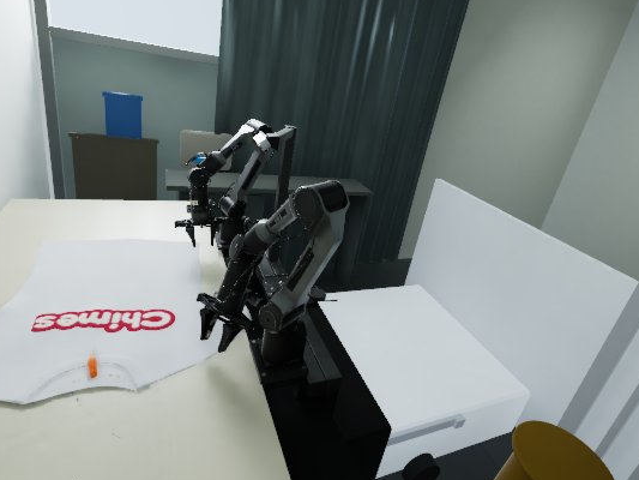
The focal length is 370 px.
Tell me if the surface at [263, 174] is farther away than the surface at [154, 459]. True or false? True.
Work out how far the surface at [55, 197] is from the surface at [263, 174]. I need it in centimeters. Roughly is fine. 111 cm.
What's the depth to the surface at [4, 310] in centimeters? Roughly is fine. 91 cm.
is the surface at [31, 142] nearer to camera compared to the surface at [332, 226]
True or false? False.
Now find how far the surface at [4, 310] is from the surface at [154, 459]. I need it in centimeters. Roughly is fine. 56 cm.
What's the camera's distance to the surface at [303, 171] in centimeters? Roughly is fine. 241 cm.
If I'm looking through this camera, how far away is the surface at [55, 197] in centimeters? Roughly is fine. 202 cm.
